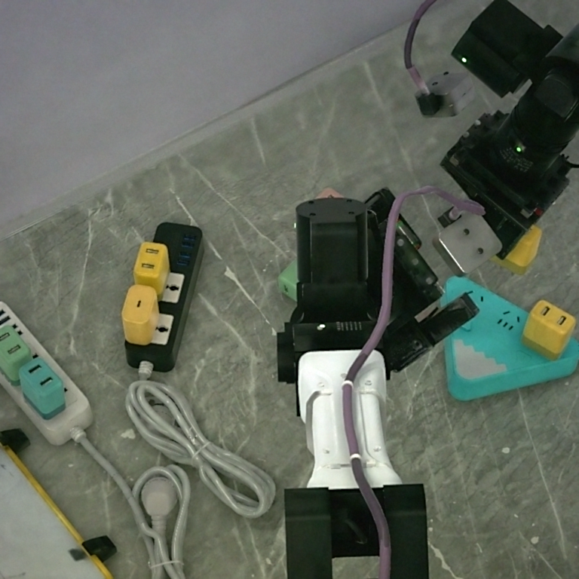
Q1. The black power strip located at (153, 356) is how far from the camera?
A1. ~1.55 metres

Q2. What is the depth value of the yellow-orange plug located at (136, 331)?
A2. ~1.53 metres

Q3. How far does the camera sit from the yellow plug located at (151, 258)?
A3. ~1.56 metres

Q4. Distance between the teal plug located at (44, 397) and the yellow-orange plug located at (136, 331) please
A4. ~0.12 metres

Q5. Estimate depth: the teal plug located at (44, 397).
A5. ~1.47 metres

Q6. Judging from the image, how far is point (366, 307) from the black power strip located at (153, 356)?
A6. ~0.37 metres

